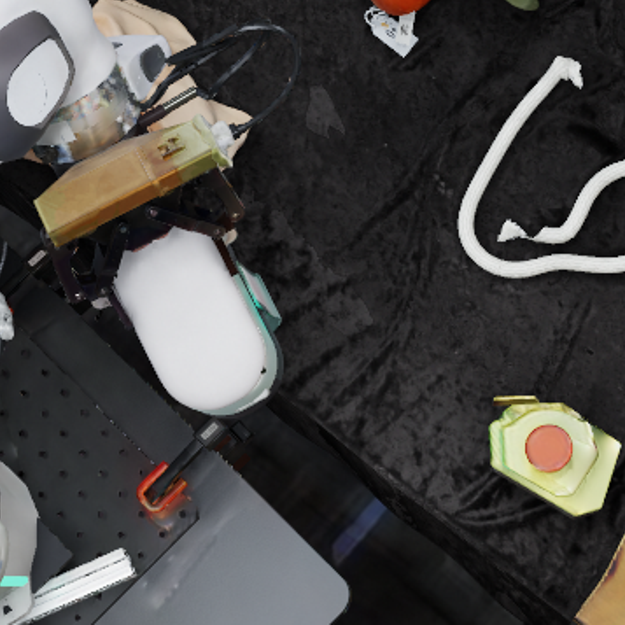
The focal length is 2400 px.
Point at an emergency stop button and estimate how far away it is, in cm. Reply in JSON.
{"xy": [559, 449], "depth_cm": 203.3}
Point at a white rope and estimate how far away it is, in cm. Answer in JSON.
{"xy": [475, 252], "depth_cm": 216.0}
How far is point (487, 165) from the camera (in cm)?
217.9
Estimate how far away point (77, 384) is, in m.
2.141
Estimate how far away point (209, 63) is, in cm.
221.7
